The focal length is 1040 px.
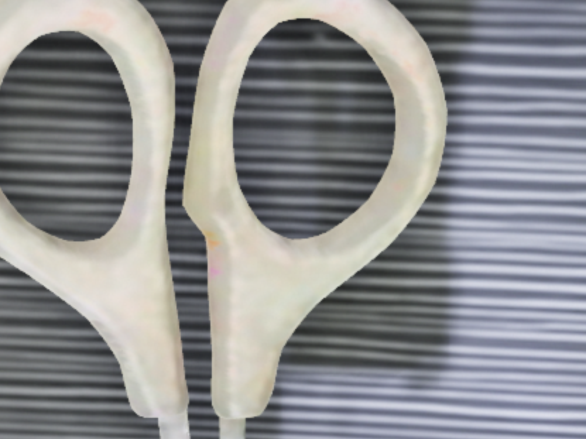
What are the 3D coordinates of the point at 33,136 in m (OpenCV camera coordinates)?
(-0.033, -0.011, 0.131)

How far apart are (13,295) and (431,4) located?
0.07 meters

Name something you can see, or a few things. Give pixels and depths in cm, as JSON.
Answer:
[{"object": "small cream handled scissors", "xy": [148, 349], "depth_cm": 10.4}]

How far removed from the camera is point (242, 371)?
0.347 feet

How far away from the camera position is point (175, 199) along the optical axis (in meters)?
0.13

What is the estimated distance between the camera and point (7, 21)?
0.09 meters

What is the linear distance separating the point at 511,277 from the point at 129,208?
0.06 m

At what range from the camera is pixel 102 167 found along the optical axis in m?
0.13

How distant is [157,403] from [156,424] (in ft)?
0.13

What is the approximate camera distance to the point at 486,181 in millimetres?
133

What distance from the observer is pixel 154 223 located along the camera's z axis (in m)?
0.10

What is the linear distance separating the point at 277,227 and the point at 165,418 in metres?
0.04

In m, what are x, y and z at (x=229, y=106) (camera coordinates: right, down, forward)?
(-0.006, -0.010, 0.096)

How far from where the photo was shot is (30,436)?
14.6 cm

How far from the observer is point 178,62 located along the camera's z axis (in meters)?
0.13
